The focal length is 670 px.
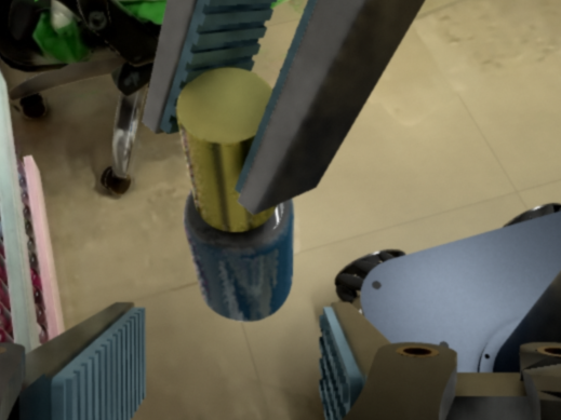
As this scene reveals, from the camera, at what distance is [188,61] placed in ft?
0.442

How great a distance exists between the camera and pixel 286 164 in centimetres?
13.0

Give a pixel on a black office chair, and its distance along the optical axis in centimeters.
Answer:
[129, 64], 112.5 centimeters

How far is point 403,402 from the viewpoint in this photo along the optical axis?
74 mm

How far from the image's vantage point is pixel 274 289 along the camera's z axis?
0.184 metres

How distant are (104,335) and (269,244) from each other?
0.047 m

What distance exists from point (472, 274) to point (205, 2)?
0.898m

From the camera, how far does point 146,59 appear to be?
3.577ft

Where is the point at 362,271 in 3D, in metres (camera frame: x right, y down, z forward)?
(0.137, 0.102, 1.113)

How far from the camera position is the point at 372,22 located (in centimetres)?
11.4

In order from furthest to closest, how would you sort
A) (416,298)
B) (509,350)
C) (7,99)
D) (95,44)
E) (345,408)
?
(95,44) > (416,298) > (7,99) > (509,350) > (345,408)

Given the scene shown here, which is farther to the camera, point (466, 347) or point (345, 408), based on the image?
point (466, 347)

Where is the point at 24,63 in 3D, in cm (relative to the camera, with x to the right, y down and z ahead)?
(-41.7, -24.0, 108.1)

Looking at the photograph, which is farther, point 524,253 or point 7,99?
point 524,253

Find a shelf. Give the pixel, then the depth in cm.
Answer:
(43, 260), 93.8 cm

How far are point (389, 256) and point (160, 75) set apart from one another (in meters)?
1.004

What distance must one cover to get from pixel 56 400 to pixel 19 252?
0.676 m

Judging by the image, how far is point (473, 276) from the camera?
96.5cm

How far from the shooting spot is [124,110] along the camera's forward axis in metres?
1.316
